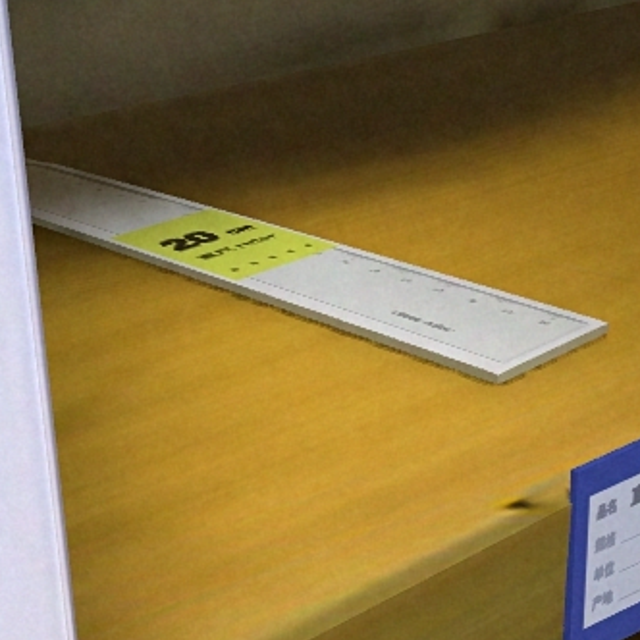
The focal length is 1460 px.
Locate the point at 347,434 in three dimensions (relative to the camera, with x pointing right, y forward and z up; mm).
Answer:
(5, 264, -21)

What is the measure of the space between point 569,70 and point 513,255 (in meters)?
0.22

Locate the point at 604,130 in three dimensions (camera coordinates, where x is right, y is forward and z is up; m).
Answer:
(0.091, 0.463, 0.061)

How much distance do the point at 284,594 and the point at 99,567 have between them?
0.03m

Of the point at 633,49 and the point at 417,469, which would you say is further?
the point at 633,49

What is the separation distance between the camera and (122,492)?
24.8 cm

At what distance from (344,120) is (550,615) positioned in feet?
0.92

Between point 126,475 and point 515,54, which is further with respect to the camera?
point 515,54

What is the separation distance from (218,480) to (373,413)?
36 millimetres

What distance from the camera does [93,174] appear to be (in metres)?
0.43

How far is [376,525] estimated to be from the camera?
0.762ft

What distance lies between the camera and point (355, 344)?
0.997 feet

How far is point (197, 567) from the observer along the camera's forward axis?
0.22 meters

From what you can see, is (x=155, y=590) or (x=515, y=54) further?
(x=515, y=54)

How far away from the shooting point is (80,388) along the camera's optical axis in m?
0.29

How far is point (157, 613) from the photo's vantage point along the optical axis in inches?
8.35

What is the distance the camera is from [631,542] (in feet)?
0.81

